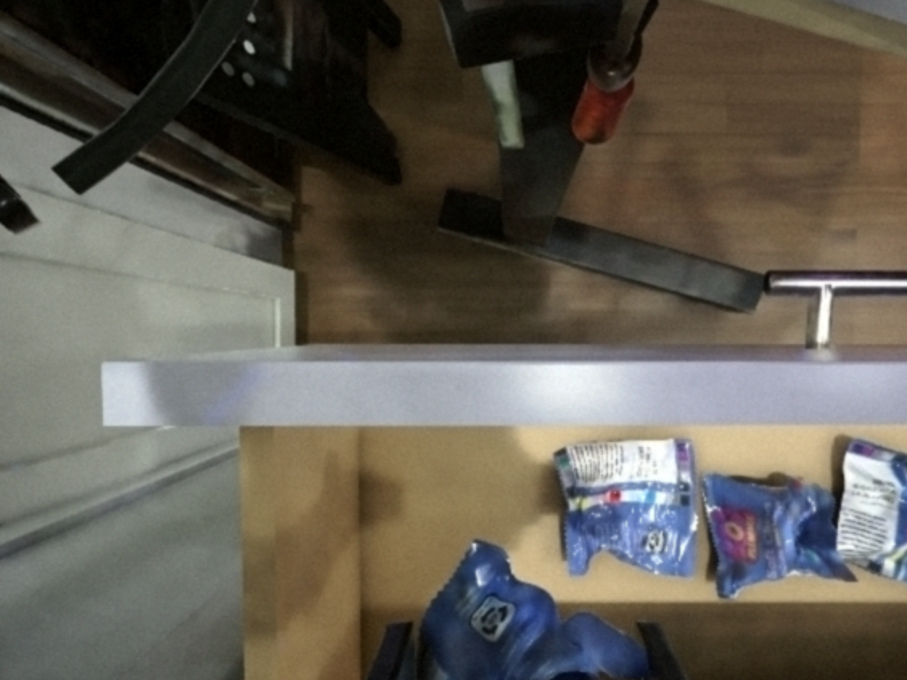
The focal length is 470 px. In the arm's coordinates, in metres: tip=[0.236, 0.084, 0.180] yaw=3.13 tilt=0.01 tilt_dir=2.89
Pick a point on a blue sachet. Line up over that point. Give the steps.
Blue sachet: at (653, 481)
Going straight down, the gripper lands at: (517, 494)
Gap right in the image ≈ 0.072 m
Gap up in the image ≈ 0.010 m
Image right, in the arm's axes = (cos(yaw), sin(yaw)) = (cos(3.13), sin(3.13)) = (-1.000, 0.012)
Image up, in the arm's axes = (-sin(yaw), cos(yaw)) = (-0.012, -1.000)
Move = gap right * image right + gap up * image up = 0.072 * (-1.000, 0.012) + 0.010 * (-0.012, -1.000) = (-0.072, -0.009) m
New position = tip + move = (0.236, 0.084) + (-0.072, -0.009) = (0.164, 0.075) m
Length of the move = sqrt((-0.072)^2 + (-0.009)^2) = 0.073 m
Already lined up (within 0.02 m)? 0.073 >= 0.02, so no
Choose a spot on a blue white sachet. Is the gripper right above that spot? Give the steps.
Blue white sachet: at (883, 520)
Going straight down, the gripper lands at: (517, 494)
Gap right in the image ≈ 0.191 m
Gap up in the image ≈ -0.008 m
Image right, in the arm's axes = (cos(yaw), sin(yaw)) = (cos(3.13), sin(3.13)) = (-1.000, 0.012)
Image up, in the arm's axes = (-sin(yaw), cos(yaw)) = (-0.012, -1.000)
Move = gap right * image right + gap up * image up = 0.191 * (-1.000, 0.012) + (-0.008) * (-0.012, -1.000) = (-0.191, 0.010) m
New position = tip + move = (0.236, 0.084) + (-0.191, 0.010) = (0.045, 0.094) m
Length of the move = sqrt((-0.191)^2 + 0.010^2) = 0.191 m
Lined up (within 0.02 m)? 0.191 >= 0.02, so no
